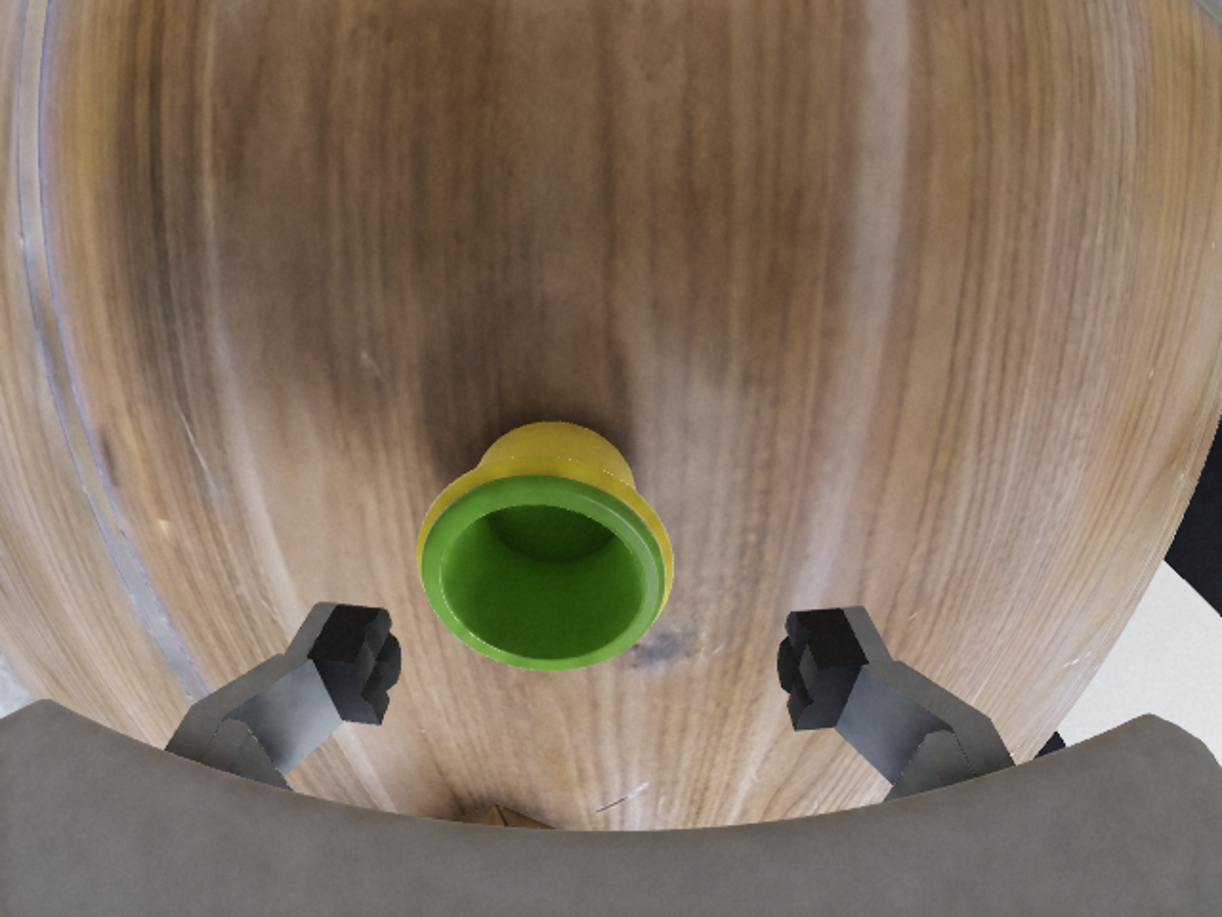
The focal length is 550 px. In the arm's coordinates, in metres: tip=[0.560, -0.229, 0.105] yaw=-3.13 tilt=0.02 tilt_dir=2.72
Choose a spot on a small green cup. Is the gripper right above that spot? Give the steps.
Small green cup: pixel (489, 562)
Going straight down, the gripper lands at: (589, 512)
Gap right in the image ≈ -0.025 m
Gap up in the image ≈ -0.008 m
Image right, in the arm's axes = (cos(yaw), sin(yaw)) = (cos(-3.13), sin(-3.13)) = (-1.000, -0.012)
Image up, in the arm's axes = (-sin(yaw), cos(yaw)) = (0.012, -1.000)
Move = gap right × image right + gap up × image up = -0.025 × (-1.000, -0.012) + (-0.008) × (0.012, -1.000) = (0.025, 0.008) m
Target = tip + move = (0.560, -0.229) + (0.025, 0.008) = (0.585, -0.221) m
Length of the move = √(0.025² + 0.008²) = 0.026 m
Lined up (within 0.02 m)? 0.026 ≥ 0.02, so no
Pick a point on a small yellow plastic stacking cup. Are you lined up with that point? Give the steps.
Small yellow plastic stacking cup: pixel (535, 451)
Going straight down, the gripper lands at: (589, 512)
Gap right in the image ≈ -0.011 m
Gap up in the image ≈ 0.025 m
Image right, in the arm's axes = (cos(yaw), sin(yaw)) = (cos(-3.13), sin(-3.13)) = (-1.000, -0.012)
Image up, in the arm's axes = (-sin(yaw), cos(yaw)) = (0.012, -1.000)
Move = gap right × image right + gap up × image up = -0.011 × (-1.000, -0.012) + 0.025 × (0.012, -1.000) = (0.011, -0.025) m
Target = tip + move = (0.560, -0.229) + (0.011, -0.025) = (0.571, -0.254) m
Length of the move = √(0.011² + (-0.025)²) = 0.027 m
Lined up (within 0.02 m)? 0.027 ≥ 0.02, so no
